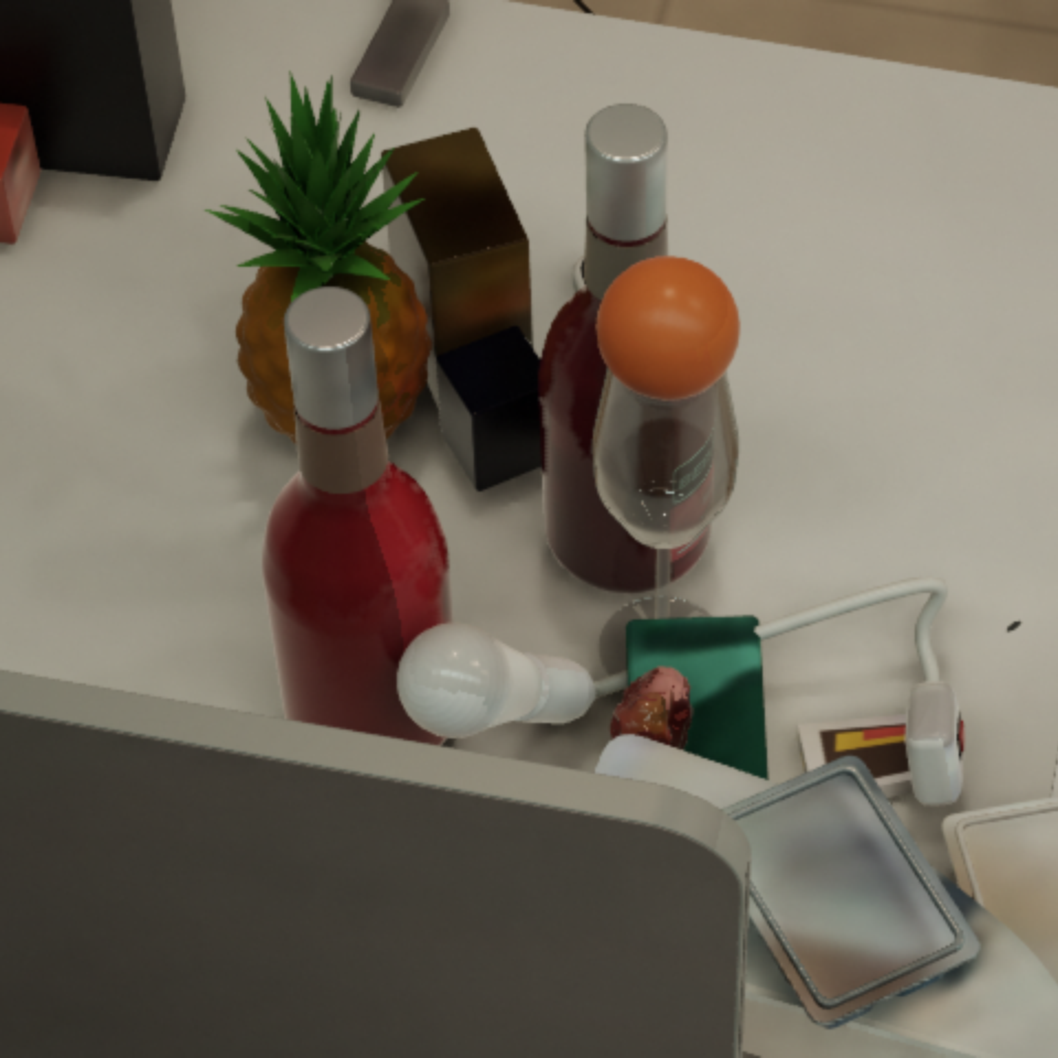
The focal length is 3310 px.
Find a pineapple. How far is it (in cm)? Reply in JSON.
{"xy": [314, 239], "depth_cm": 151.4}
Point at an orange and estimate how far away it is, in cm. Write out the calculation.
Location: (655, 333)
Opposite edges: (617, 276), (719, 378)
Apparent size = √((719 - 617)² + (378 - 276)²) = 144 px
Physical size ≈ 5.9 cm
Depth = focal length · physical size / apparent size = 3310 · 5.9 / 144 = 135.6 cm
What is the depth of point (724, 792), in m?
1.42
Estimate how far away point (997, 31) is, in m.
2.87
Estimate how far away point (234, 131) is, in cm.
175.5
